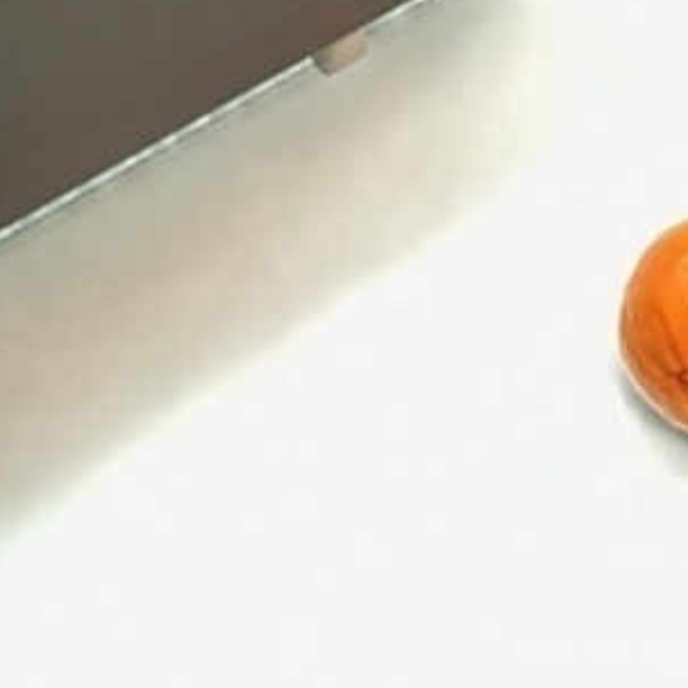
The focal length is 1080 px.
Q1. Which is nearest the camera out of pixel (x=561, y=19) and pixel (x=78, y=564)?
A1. Pixel (x=78, y=564)

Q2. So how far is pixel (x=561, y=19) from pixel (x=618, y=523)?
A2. 220 mm

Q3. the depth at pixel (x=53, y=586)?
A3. 394 mm

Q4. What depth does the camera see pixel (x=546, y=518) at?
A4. 380 mm

